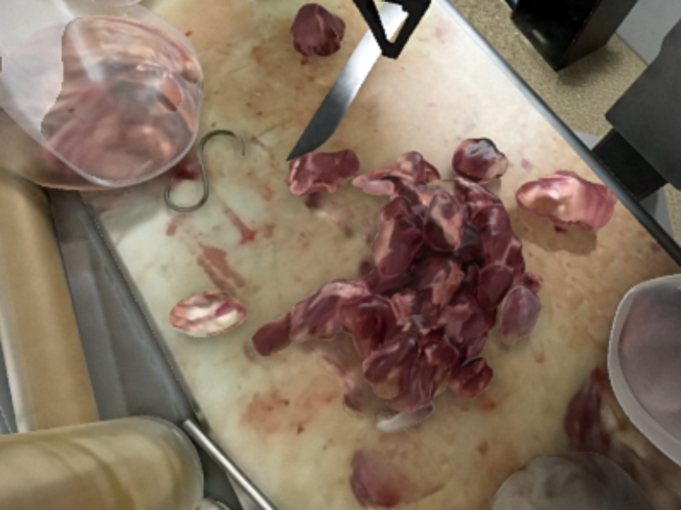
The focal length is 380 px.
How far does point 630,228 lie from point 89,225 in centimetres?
57.4

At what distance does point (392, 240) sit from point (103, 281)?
0.28 m

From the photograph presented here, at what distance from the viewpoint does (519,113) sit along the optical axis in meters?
0.45

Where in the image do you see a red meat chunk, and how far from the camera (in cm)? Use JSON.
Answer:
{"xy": [591, 201], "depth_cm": 37.0}

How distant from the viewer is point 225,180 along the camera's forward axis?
41.9 centimetres

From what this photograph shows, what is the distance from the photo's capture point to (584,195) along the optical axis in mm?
372

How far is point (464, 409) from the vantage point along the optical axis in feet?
1.08

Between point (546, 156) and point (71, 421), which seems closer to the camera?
point (71, 421)

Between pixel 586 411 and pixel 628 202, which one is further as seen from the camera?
pixel 628 202

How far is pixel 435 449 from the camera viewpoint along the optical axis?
0.32 metres

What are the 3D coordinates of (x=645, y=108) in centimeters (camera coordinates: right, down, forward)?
(43.8, -20.5, 51.1)

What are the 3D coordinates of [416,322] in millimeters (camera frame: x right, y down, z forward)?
(71, 61, 327)

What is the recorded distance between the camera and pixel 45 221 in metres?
0.39

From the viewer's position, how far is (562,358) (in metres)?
0.34

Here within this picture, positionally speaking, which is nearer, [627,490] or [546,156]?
[627,490]

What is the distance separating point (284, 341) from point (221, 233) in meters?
0.13

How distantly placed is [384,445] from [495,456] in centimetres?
9.9

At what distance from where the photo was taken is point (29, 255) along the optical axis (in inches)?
14.25
